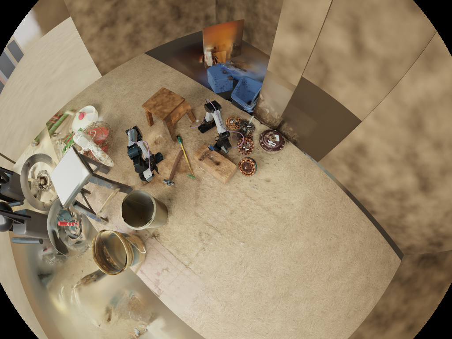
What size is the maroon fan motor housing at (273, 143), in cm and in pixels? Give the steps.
Actual size ≈ 25.1 cm
Endpoints: (262, 132), (281, 151)
Size in the image = √((281 - 262)² + (151 - 132)²) = 27 px
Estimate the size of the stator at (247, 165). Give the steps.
Actual size ≈ 16.3 cm
Endpoints: (241, 158), (254, 174)
Size in the image = √((254 - 241)² + (174 - 158)²) = 21 px
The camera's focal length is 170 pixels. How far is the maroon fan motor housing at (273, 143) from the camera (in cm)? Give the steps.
Depth = focal length · actual size / size in the image = 170 · 25.1 / 27 = 158.0 cm
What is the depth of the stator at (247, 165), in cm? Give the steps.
Depth = focal length · actual size / size in the image = 170 · 16.3 / 21 = 132.0 cm
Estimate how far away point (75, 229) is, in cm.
127.3
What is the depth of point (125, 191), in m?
1.33
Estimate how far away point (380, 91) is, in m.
0.69
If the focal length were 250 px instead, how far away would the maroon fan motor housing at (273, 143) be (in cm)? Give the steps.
Depth = focal length · actual size / size in the image = 250 · 25.1 / 27 = 232.4 cm
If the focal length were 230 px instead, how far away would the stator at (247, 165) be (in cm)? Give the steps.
Depth = focal length · actual size / size in the image = 230 · 16.3 / 21 = 178.5 cm
